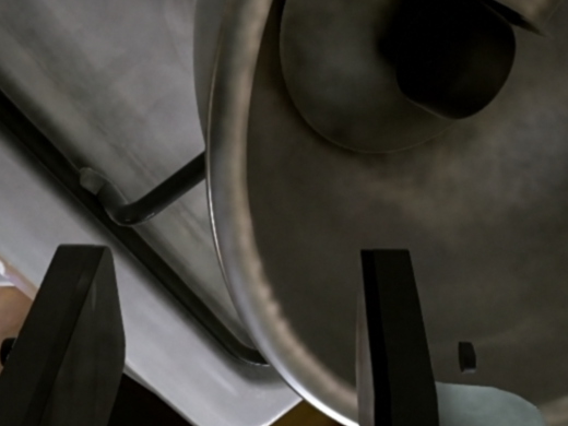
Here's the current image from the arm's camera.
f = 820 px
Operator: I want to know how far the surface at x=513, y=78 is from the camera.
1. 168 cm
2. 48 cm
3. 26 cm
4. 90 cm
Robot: 3.
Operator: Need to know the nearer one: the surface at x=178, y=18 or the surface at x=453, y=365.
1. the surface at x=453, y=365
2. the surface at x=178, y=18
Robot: 1.
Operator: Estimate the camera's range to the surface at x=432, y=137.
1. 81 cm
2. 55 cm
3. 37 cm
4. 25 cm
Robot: 4.
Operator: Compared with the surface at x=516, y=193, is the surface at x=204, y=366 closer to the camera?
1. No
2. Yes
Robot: 1.
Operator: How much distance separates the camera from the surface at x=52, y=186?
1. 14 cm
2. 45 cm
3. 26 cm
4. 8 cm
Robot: 3.
